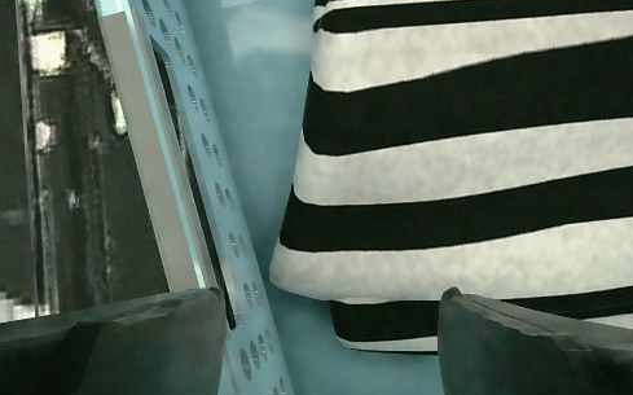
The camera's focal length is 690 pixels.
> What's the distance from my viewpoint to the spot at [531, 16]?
21.5 cm
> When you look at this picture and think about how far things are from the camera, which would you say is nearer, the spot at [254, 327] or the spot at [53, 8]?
the spot at [254, 327]
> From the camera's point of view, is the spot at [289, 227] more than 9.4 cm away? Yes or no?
yes
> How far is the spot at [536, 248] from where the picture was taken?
21.7 cm
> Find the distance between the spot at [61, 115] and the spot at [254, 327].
11.1 cm
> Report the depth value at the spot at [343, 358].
23.7 cm
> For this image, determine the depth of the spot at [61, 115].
24.9 cm
